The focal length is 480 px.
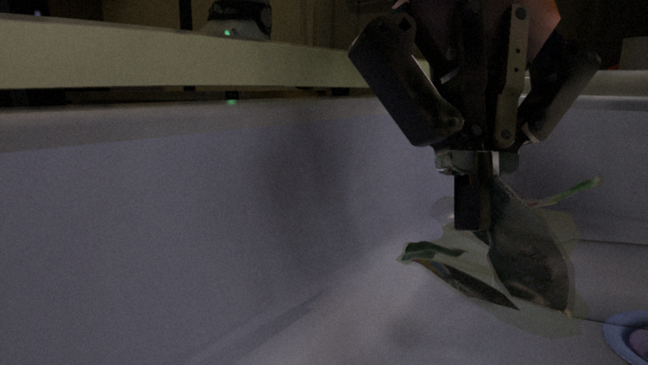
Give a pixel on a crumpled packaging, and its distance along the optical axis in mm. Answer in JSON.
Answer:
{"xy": [543, 240], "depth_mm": 196}

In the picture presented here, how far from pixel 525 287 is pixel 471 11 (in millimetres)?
123

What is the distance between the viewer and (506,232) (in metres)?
0.208

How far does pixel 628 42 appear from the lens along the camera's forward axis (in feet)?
2.269

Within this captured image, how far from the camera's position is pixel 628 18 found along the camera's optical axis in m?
1.318

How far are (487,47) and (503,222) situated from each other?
8.2cm

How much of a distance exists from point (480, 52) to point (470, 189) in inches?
2.46

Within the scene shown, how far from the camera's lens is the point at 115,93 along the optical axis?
85.6 centimetres

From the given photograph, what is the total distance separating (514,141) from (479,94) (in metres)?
0.027

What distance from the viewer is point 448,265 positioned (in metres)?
0.210

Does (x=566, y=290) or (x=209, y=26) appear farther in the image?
(x=209, y=26)

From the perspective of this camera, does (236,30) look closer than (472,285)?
No

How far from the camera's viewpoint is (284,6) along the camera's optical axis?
2030mm

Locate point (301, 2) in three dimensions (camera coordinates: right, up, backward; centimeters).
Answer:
(-9.3, 73.9, -197.9)

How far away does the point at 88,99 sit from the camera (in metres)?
0.880

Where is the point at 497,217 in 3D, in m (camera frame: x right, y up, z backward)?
(0.077, -0.015, -0.213)

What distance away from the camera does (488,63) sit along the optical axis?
0.227 metres

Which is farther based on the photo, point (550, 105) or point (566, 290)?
point (550, 105)
